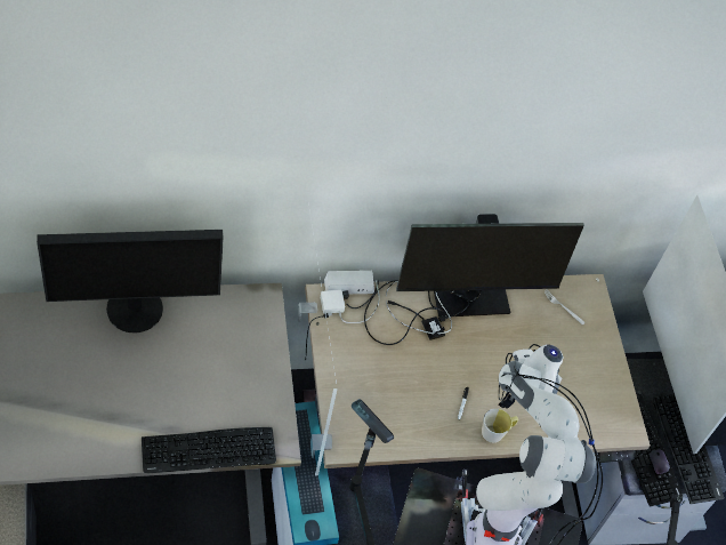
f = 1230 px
- What's the range from the camera to the keyboard seen at x=235, y=445? Answer in centimeters. Just the number.
= 418
- Camera distance of the black monitor seen at x=478, y=259? Answer in centimeters. Just the number.
= 441
- How far off is pixel x=323, y=209 from whoever took this picture? Answer in centimeters. Just the number.
= 437
